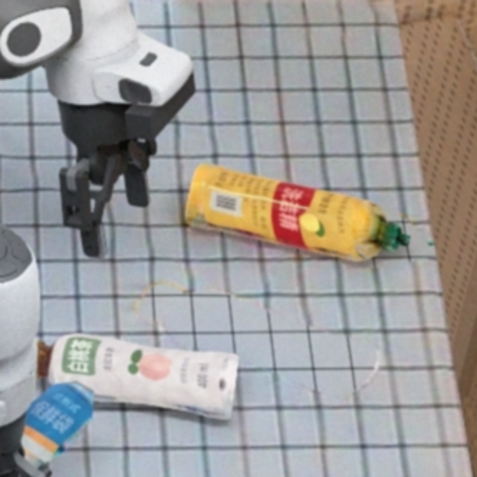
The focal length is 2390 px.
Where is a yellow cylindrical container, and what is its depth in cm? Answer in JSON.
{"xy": [351, 232], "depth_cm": 241.7}
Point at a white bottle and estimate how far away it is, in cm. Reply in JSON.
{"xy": [96, 362], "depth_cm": 227.9}
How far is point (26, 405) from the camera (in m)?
1.958
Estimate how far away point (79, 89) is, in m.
2.134
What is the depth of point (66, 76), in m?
2.132
